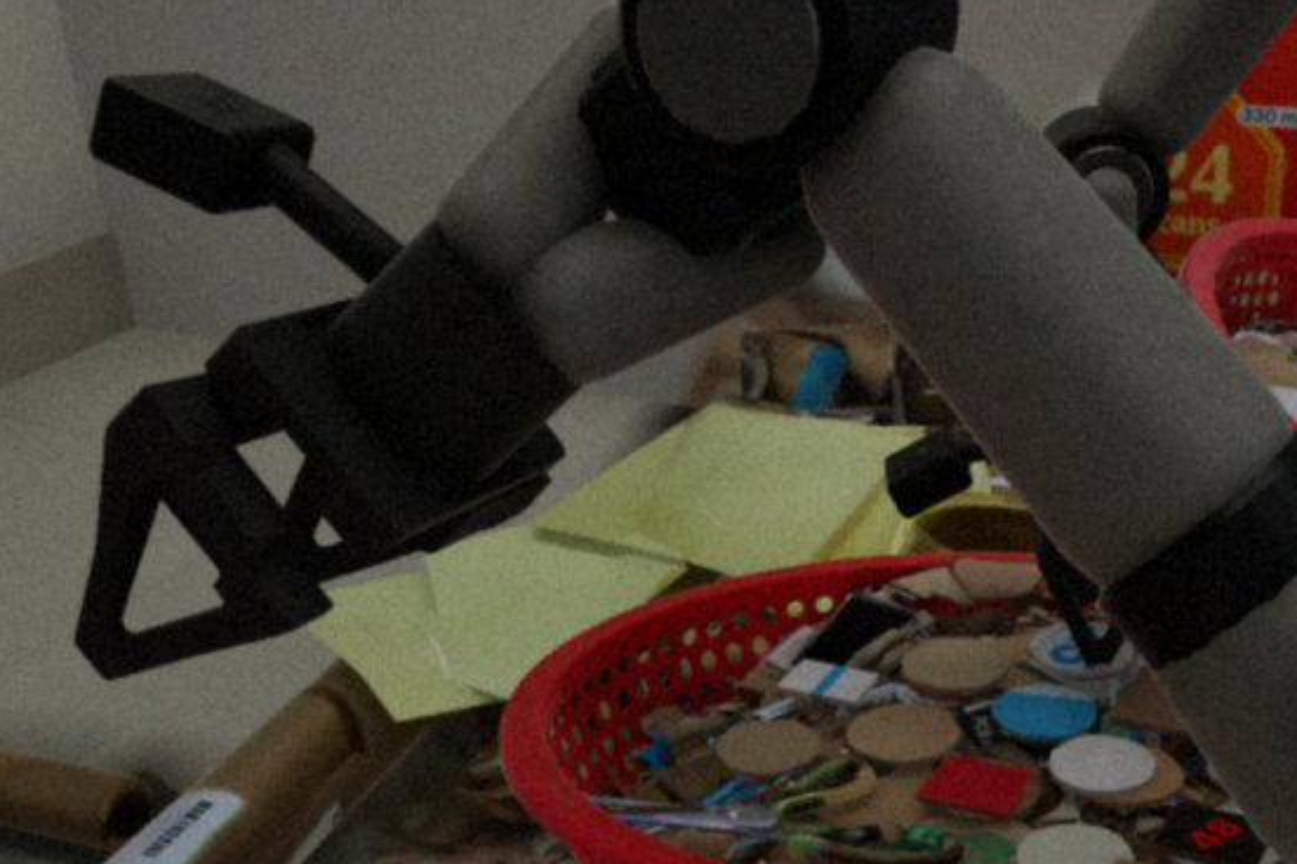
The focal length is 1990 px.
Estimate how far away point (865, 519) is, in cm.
142.7
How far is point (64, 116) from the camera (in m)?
2.083
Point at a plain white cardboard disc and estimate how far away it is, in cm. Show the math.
Pixel: (1083, 771)
Edges: (1049, 766), (1155, 766)
Apparent size = 1155 - 1049 = 106 px
Actual size ≈ 5.3 cm
Distance from the camera = focal length · actual size / apparent size = 1990 · 5.3 / 106 = 99.5 cm
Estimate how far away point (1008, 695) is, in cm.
107.4
